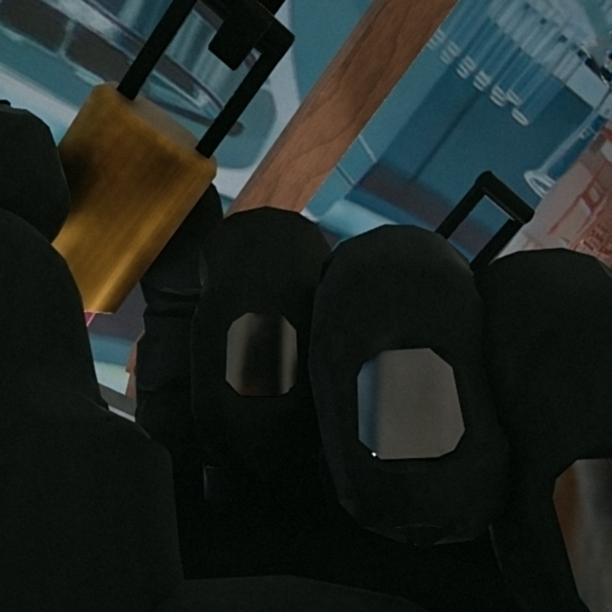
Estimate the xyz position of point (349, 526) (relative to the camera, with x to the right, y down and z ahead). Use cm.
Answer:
(0.6, 3.0, 7.3)

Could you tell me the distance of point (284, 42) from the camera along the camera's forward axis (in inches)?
3.59

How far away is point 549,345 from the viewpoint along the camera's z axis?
0.140 ft

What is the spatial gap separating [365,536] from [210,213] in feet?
0.238

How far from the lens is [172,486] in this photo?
0.047 metres

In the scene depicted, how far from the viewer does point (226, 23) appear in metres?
0.087

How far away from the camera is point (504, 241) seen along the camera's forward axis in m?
0.155

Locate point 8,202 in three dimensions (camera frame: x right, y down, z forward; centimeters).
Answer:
(-3.8, -1.3, 6.9)

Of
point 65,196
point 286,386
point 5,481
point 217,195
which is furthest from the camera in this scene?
point 217,195

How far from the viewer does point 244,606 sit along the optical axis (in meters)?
0.035

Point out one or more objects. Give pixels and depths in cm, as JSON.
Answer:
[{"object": "weight", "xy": [251, 15], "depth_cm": 8.4}]

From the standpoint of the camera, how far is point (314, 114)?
172mm

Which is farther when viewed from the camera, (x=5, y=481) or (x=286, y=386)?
(x=286, y=386)

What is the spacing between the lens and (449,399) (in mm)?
42

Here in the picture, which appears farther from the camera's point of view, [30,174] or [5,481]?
[30,174]

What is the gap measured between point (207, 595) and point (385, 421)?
0.017m

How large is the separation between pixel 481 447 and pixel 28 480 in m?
0.031

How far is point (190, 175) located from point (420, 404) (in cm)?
6.6
